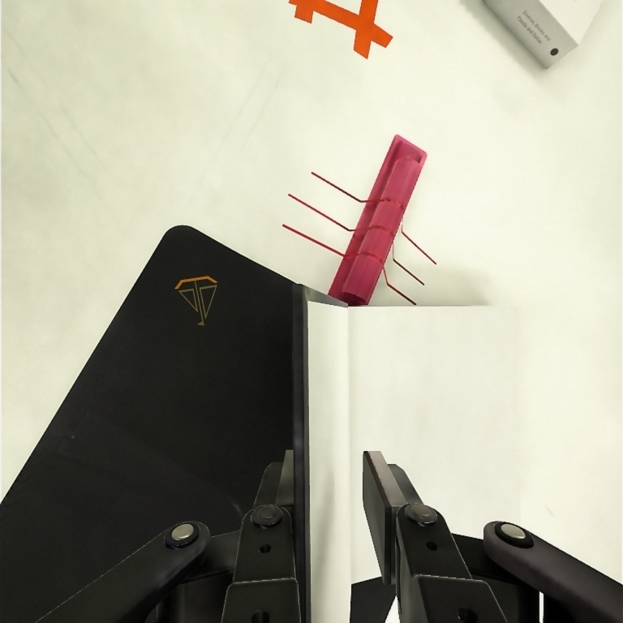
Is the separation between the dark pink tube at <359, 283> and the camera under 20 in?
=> yes
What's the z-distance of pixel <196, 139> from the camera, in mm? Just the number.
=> 295
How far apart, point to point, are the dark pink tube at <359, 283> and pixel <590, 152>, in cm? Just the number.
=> 39.0
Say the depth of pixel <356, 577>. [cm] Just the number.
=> 26.7
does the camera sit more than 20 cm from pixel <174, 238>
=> yes
